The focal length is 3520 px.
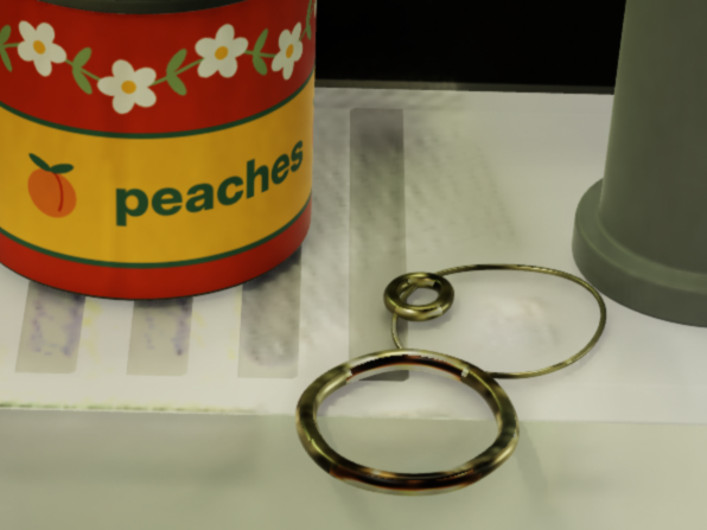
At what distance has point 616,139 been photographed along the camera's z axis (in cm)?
60.4

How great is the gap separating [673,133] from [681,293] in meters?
0.028

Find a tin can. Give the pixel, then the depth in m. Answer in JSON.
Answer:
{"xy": [199, 133], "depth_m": 0.586}

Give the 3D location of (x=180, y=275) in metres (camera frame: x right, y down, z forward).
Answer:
(-0.029, 0.002, 0.599)

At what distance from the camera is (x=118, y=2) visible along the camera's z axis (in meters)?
0.571

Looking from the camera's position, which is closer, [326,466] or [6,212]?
[326,466]

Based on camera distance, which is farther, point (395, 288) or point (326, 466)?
point (395, 288)

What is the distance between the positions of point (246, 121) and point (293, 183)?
21 mm

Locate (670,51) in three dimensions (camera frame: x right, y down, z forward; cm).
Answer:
(5.3, -3.5, 58.5)

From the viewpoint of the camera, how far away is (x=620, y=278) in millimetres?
603

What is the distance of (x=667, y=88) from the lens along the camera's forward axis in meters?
0.588

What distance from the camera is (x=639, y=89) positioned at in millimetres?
593

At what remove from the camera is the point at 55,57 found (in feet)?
1.903

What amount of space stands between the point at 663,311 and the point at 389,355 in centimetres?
5.1

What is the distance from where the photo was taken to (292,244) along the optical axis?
0.614 metres

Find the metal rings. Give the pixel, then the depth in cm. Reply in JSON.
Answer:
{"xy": [433, 312], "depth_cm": 59.6}

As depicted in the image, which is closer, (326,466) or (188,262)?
(326,466)

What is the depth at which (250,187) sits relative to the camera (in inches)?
23.52

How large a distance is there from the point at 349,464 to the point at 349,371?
0.093 feet
